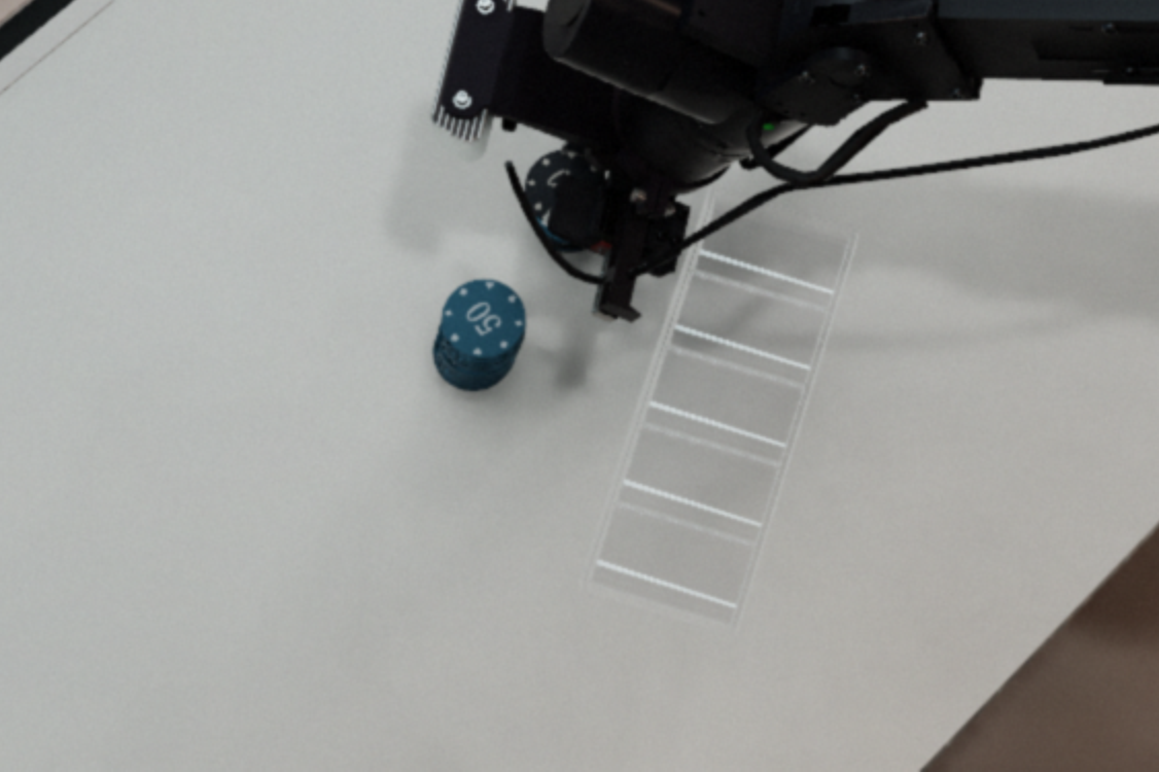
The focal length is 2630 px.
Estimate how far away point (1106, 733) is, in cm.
193.3
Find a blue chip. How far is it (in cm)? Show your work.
Location: (470, 328)
Edge pixels: (441, 320), (524, 320)
Size in the image = 524 - 441 = 83 px
Actual size ≈ 3.8 cm
Distance = focal length × actual size / size in the image = 2630 × 3.8 / 83 = 120.4 cm
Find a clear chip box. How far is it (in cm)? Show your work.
Location: (698, 375)
Edge pixels: (642, 386), (798, 434)
Size in the image = √((798 - 642)² + (434 - 386)²) = 163 px
Actual size ≈ 7.5 cm
Distance = focal length × actual size / size in the image = 2630 × 7.5 / 163 = 121.0 cm
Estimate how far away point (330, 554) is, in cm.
121.1
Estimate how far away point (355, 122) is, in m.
1.292
